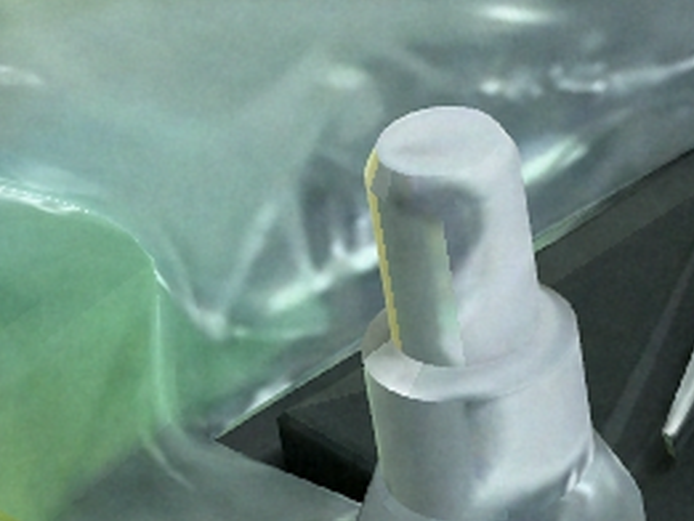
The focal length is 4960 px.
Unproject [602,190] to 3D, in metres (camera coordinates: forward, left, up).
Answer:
(0.665, -0.034, 0.009)

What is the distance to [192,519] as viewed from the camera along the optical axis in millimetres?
611

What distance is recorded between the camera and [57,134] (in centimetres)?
67.1

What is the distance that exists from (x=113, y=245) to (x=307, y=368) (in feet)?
0.165

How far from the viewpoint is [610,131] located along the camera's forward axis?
2.197ft

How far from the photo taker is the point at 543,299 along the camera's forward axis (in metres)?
0.517

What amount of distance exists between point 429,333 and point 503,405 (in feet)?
0.035

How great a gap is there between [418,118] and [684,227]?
14.5 cm

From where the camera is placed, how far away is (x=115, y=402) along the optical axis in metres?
0.610

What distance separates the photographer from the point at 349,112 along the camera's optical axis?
0.674 metres

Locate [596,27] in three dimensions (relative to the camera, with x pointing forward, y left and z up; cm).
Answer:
(67.6, -3.4, 3.2)

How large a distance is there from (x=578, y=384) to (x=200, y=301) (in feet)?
0.466

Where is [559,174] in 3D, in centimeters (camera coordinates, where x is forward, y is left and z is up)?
(66.7, -2.9, 1.2)

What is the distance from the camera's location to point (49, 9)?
27.44 inches

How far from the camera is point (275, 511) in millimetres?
615

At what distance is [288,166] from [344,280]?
20 millimetres

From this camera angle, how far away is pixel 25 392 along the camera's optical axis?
59.7 centimetres
